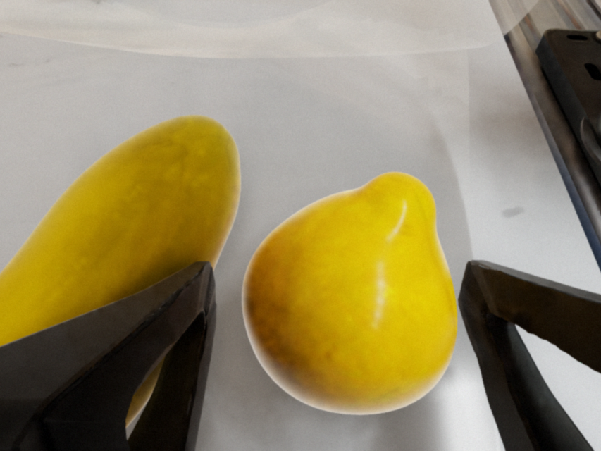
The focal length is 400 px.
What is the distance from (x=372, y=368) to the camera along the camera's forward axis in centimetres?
7.8

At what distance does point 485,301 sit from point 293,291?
53 millimetres

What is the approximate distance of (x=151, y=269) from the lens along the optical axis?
10.1cm

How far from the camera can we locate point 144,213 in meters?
0.107

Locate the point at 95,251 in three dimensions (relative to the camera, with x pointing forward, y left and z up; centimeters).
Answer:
(9.8, 5.1, -0.6)

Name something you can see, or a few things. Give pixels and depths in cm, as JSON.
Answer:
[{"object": "yellow lemon", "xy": [325, 324], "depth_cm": 7.9}]

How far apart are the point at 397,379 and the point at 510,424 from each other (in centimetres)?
3.3

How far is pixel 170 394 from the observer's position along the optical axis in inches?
3.55

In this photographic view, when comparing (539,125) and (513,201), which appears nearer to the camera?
(513,201)

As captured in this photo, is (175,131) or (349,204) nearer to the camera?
(349,204)

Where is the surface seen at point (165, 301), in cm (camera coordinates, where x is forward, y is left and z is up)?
(7.2, 2.4, -1.4)

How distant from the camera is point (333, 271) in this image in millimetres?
81

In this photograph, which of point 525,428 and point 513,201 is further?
point 513,201

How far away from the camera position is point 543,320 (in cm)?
8.0

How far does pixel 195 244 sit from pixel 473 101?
167 mm

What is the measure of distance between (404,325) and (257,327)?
0.032 metres

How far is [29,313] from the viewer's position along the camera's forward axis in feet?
0.285

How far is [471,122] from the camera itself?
19.9cm
